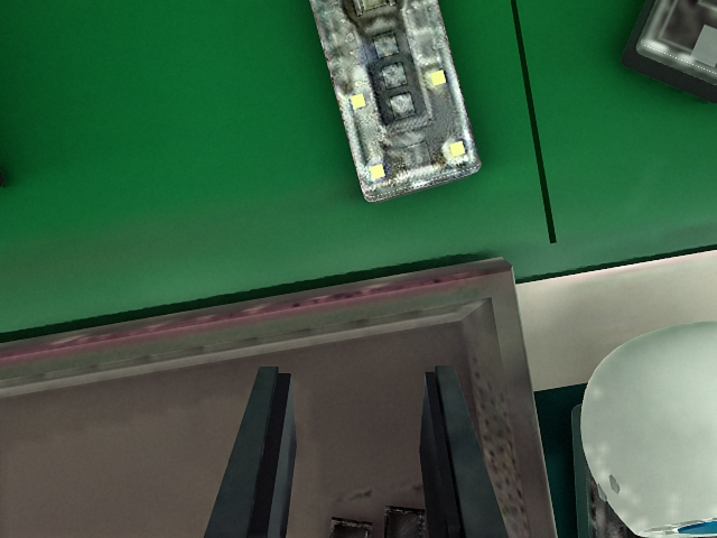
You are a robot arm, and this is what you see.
Operator: Euclidean distance, fingertips → the electronic gadget at (410, 67)?
A) 24.1 cm
B) 12.7 cm
C) 46.0 cm
Robot: B
Operator: wrist view, fingers at the point at (9, 517), up or down?
A) up
B) down
Robot: B
Operator: Give the lateral move that would center the gripper on the point at (9, 517).
A) left by 13.4 cm
B) right by 13.4 cm
Robot: A
